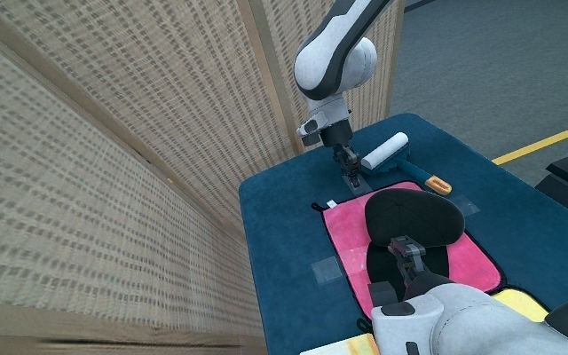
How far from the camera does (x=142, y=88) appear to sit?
493 mm

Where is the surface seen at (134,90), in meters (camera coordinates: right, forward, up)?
(-0.361, 0.489, 0.209)

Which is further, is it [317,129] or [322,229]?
[322,229]

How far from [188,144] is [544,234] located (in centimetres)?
89.1

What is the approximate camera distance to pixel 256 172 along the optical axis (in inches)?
32.30

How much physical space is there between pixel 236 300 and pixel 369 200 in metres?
0.583

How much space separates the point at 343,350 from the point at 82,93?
0.763m

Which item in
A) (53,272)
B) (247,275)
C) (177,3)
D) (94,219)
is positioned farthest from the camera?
(247,275)

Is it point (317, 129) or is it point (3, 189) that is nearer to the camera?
point (3, 189)

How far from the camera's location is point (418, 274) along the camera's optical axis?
0.881ft

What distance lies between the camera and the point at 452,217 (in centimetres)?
41.9

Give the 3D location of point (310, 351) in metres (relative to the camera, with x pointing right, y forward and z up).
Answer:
(0.051, 0.391, -0.337)

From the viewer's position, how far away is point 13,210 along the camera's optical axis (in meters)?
0.250

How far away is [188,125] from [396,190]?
0.585 m

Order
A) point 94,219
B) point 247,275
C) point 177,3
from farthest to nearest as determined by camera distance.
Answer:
point 247,275 → point 177,3 → point 94,219

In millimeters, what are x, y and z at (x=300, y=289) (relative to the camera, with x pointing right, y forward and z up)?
(38, 470, -260)

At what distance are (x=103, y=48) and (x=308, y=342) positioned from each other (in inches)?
28.90

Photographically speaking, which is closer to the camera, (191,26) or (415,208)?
(415,208)

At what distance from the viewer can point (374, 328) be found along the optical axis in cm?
21.2

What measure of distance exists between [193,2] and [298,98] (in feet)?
1.179

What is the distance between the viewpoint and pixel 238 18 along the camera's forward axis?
0.471m

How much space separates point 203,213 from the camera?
80.6 cm

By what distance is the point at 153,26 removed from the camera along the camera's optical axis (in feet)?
1.415
